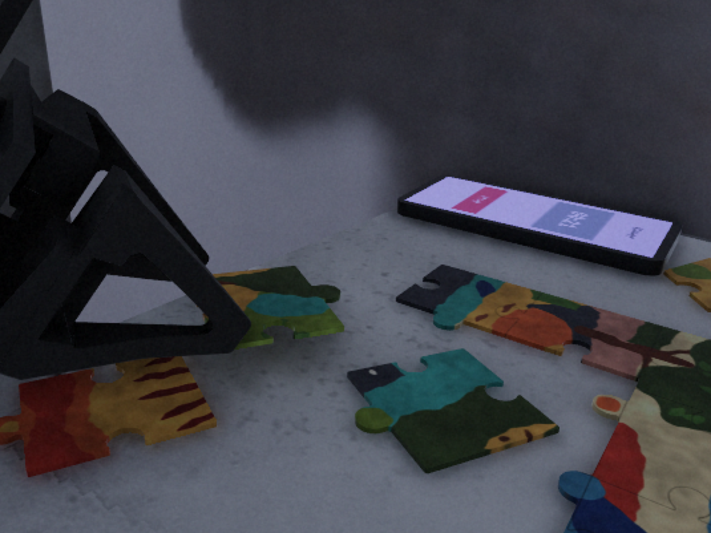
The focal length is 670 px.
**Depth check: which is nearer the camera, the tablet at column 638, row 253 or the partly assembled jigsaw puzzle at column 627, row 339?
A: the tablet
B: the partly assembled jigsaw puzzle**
B

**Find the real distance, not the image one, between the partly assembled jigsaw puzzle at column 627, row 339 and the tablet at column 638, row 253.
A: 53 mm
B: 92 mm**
B

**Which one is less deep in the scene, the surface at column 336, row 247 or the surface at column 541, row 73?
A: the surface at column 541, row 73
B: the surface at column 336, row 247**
B

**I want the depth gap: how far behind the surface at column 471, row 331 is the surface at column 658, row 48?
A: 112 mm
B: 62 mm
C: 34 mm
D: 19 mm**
A

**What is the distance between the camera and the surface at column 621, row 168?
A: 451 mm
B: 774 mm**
A

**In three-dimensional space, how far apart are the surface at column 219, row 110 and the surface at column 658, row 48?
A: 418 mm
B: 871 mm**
A

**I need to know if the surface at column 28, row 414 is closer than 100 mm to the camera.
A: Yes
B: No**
B

